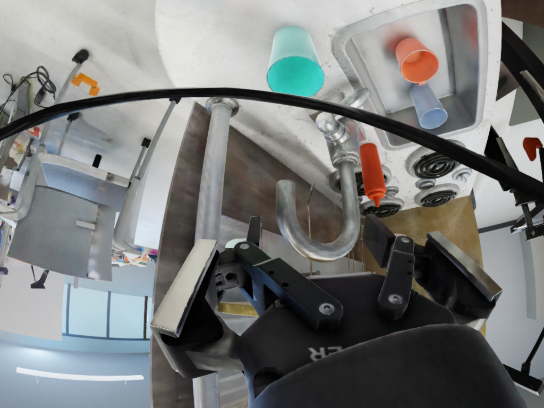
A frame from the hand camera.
Query: Where along the depth axis is the chair at (59, 220), counting from the camera (centimetres)? Return JSON.
Result: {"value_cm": 49.3}
Query: Where along the depth axis is the teal cup at (297, 66), counting from the camera (centimetres)? Return JSON.
Result: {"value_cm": 20.6}
Query: Where along the depth axis is the faucet at (285, 210), counting from the camera (centimetres)? Return JSON.
Result: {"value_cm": 21.8}
Query: Where along the depth axis is the tap lever at (325, 121), counting from the camera (centimetres)? Return JSON.
Result: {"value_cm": 24.6}
Query: Where along the depth axis is the spot at pixel (239, 314), counting from the camera (centimetres)? Return JSON.
Result: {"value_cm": 18.8}
Query: Where along the depth axis is the light blue cup at (429, 114), counting from the camera (centimetres)? Return JSON.
Result: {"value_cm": 30.5}
